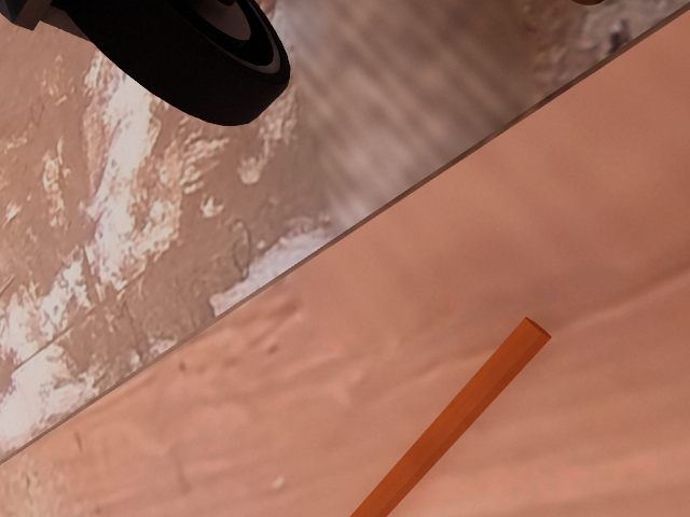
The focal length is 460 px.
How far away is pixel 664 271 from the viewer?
5.59 inches

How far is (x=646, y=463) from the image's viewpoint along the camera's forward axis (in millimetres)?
144

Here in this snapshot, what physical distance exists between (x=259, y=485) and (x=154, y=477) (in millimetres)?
79

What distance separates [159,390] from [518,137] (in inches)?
8.93

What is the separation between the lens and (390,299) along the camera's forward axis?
18.9 centimetres

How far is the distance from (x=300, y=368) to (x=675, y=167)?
0.161 metres

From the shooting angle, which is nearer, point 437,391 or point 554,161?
point 554,161

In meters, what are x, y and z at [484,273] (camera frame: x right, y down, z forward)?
(0.051, 0.005, 0.170)

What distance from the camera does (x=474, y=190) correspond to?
17.2cm

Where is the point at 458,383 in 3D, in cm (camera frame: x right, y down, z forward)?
(4.3, 4.8, 17.4)

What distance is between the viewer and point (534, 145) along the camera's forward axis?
0.161m

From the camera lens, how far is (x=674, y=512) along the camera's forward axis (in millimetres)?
140

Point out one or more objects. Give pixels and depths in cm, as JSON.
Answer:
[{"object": "orange pencil", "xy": [469, 405], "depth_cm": 16.5}]

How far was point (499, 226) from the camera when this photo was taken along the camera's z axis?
0.167 m

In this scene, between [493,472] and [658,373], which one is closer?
[658,373]

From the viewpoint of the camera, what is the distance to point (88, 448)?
29.5 centimetres

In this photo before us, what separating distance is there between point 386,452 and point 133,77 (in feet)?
0.806
